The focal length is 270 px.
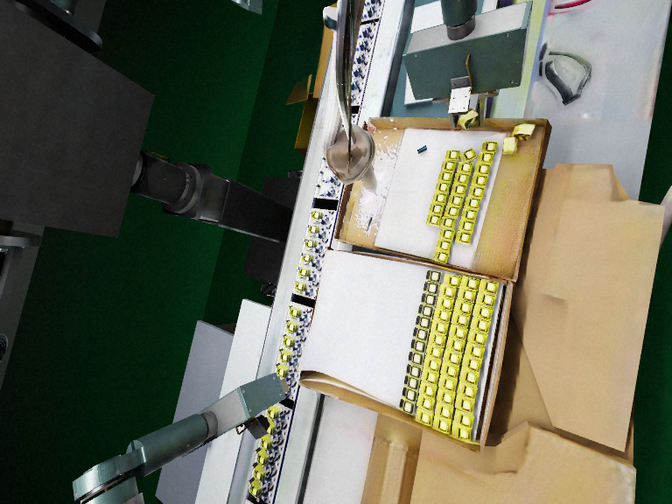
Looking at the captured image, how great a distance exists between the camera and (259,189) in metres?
1.823

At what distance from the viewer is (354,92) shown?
0.670 m

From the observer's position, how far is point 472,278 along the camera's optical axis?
46.1 centimetres

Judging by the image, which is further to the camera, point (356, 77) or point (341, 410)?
point (356, 77)

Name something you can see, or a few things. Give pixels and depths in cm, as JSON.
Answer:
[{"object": "brown cardboard tray", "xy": [332, 387], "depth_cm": 54.3}, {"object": "white foam sheet", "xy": [415, 181], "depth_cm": 56.7}, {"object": "circuit board panel", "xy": [267, 488], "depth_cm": 62.6}]

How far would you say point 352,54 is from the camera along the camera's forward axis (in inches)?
7.32

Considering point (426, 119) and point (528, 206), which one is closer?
point (528, 206)

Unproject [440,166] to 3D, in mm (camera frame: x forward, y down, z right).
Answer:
(549, -172, 211)

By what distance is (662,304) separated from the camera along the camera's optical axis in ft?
3.100

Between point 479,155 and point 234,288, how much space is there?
164.8 centimetres

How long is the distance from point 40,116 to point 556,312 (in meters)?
0.897

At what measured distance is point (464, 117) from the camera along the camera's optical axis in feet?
1.613

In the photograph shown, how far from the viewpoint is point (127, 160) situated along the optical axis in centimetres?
55.6

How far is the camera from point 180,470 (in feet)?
4.605

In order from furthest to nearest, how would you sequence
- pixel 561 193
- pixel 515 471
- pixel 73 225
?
pixel 73 225 > pixel 561 193 > pixel 515 471

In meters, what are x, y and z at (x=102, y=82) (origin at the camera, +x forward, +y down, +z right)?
(0.501, -0.312, -0.430)

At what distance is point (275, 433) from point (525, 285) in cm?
61.1

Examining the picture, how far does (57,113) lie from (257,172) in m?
1.429
